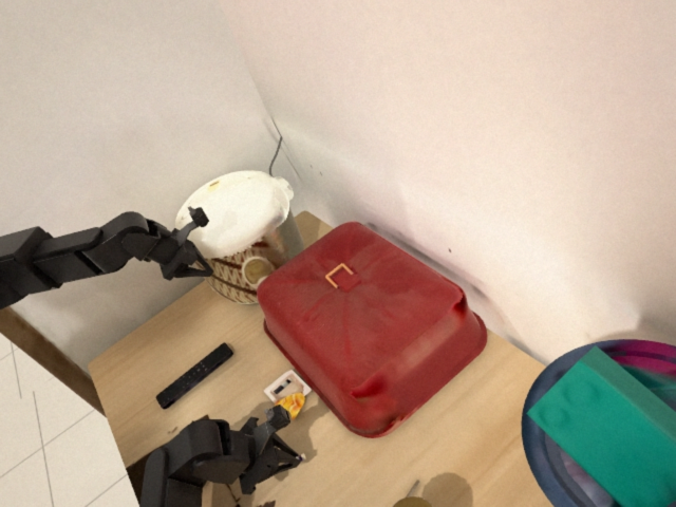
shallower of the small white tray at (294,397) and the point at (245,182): The small white tray at (294,397).
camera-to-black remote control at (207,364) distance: 110.2 cm.
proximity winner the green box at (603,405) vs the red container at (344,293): The green box.
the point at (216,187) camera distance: 116.7 cm.
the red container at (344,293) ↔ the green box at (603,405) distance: 55.1 cm.
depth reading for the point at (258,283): 113.3 cm.
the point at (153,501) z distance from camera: 68.1 cm.
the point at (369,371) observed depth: 83.5 cm.
